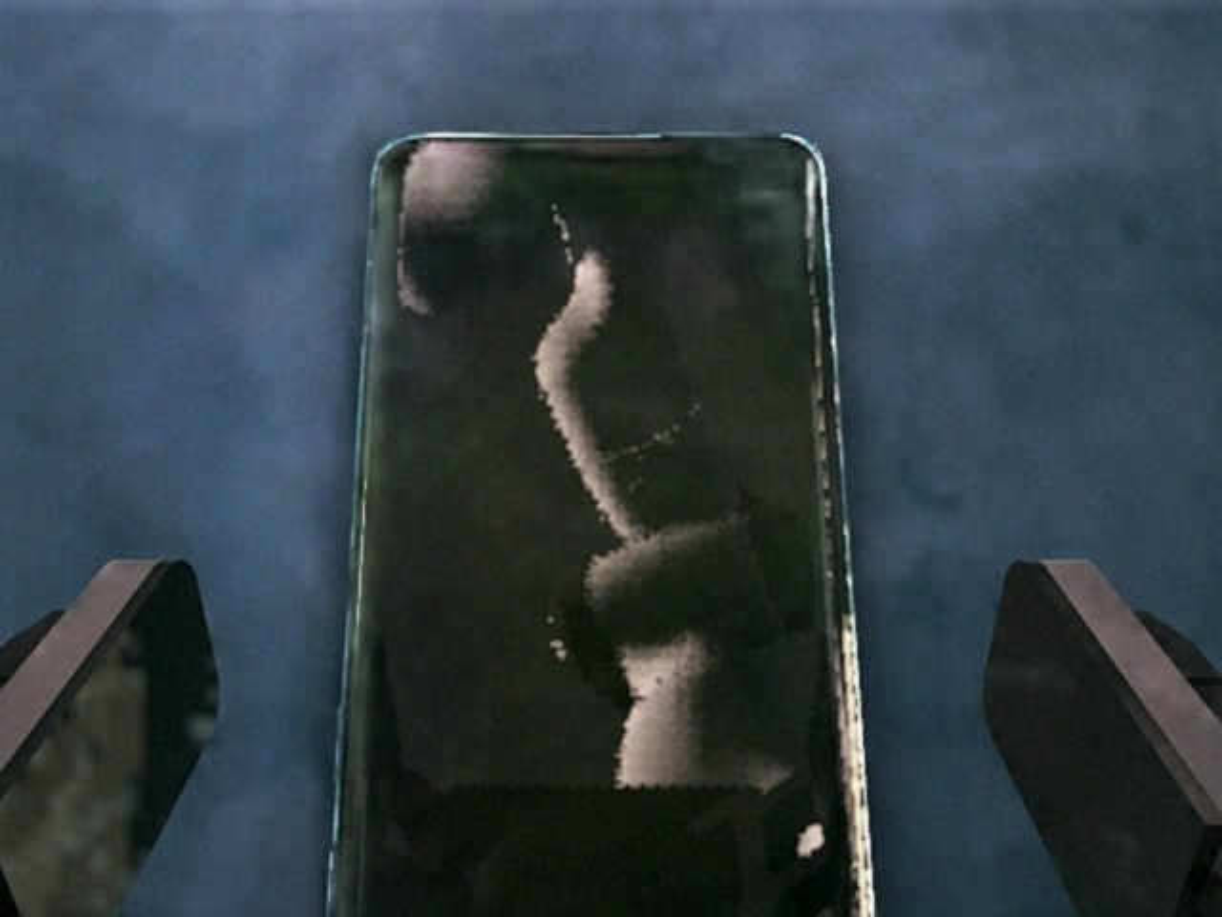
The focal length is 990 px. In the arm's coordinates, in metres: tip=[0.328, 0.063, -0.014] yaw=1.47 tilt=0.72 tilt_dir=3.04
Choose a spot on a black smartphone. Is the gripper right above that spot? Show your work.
Black smartphone: at (596, 692)
Spot straight below the gripper: (602, 623)
Offset right in the image ≈ -0.001 m
Offset up in the image ≈ -0.010 m
Image right, in the arm's axes = (cos(yaw), sin(yaw)) = (cos(1.47), sin(1.47)) = (0.101, 0.995)
Image up, in the arm's axes = (-sin(yaw), cos(yaw)) = (-0.995, 0.101)
Move = offset right × image right + offset up × image up = -0.001 × (0.101, 0.995) + (-0.010) × (-0.995, 0.101) = (0.010, -0.002) m
Goal = tip + move = (0.328, 0.063) + (0.010, -0.002) = (0.338, 0.061) m
Distance to move = √(0.010² + (-0.002)²) = 0.010 m
Lined up (within 0.02 m)? 0.010 < 0.02, so yes
